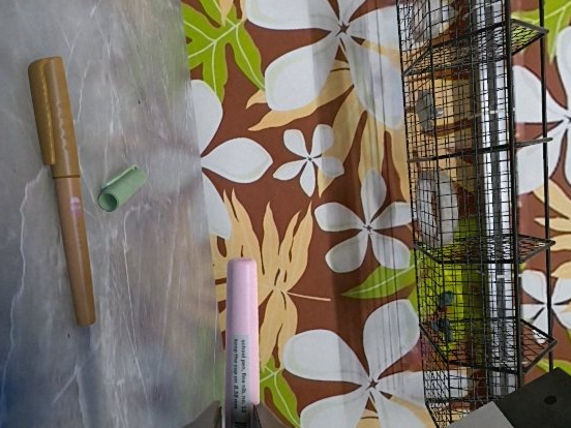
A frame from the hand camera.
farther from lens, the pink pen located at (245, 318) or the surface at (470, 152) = the surface at (470, 152)
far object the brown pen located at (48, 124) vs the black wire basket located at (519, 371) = the black wire basket
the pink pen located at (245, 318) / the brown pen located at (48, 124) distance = 13.4cm
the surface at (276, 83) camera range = 55.2cm
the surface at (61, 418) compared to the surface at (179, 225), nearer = the surface at (61, 418)
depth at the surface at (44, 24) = 19.6cm
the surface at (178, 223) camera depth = 40.3cm
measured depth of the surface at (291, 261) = 57.1cm
